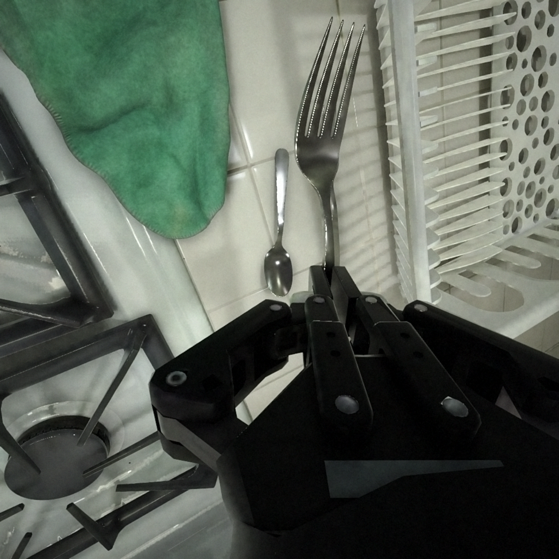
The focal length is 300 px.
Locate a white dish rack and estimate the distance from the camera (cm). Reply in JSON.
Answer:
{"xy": [423, 260], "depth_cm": 21.0}

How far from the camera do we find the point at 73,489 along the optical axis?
0.965 ft

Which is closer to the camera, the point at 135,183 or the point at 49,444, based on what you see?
the point at 135,183

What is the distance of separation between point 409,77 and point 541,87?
312 mm

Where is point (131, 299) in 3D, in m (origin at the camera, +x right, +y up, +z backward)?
(-0.129, -0.018, -0.261)

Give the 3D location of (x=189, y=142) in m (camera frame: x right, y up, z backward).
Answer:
(-0.068, 0.103, -0.224)

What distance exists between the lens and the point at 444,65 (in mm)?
299

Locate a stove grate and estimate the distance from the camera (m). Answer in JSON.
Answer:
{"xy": [59, 233], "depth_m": 0.218}

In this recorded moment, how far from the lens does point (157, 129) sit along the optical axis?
0.680 ft

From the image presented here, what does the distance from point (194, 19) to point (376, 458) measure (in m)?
0.261

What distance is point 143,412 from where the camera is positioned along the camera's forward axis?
0.328 m

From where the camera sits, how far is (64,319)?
0.219 m

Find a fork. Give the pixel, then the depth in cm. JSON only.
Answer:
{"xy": [320, 167], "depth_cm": 15.4}

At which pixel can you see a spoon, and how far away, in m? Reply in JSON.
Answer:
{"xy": [275, 265], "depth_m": 0.290}

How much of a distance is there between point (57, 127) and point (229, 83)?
0.412ft

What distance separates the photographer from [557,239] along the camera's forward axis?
0.373 m

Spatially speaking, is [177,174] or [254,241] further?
[254,241]

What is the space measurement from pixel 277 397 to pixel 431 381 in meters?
0.040

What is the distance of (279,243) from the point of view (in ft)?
0.926

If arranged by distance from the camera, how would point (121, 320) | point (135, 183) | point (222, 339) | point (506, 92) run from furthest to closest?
point (506, 92) → point (121, 320) → point (135, 183) → point (222, 339)

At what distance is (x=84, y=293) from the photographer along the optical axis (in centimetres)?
23.8
